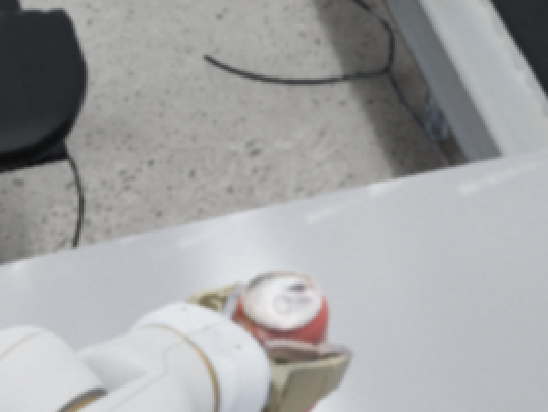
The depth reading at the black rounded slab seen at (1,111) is 155 cm.
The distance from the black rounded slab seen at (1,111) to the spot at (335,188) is 89 cm.
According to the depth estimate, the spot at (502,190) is 121 cm from the camera.
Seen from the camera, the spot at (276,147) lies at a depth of 239 cm.
